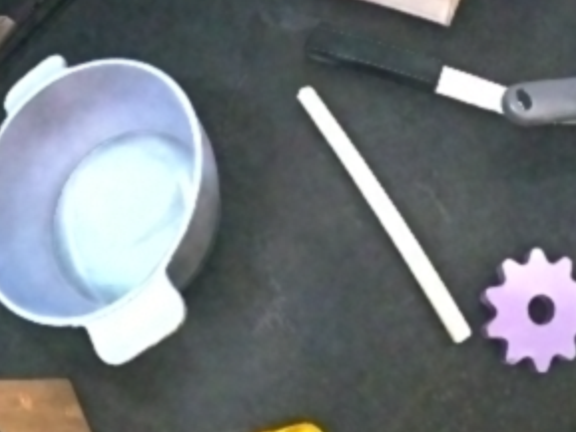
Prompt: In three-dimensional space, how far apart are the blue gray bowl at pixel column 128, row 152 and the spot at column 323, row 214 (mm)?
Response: Approx. 110 millimetres

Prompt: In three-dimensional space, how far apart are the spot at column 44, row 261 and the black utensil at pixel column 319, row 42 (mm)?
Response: Approx. 182 millimetres

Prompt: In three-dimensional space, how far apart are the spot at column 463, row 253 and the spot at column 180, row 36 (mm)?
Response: Approx. 200 millimetres

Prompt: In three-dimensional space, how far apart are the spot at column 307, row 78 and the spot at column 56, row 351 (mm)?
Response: Approx. 195 millimetres

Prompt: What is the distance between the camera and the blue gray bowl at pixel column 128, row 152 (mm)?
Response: Approx. 232 millimetres

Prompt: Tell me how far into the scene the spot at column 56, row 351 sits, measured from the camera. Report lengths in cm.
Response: Approx. 21 centimetres

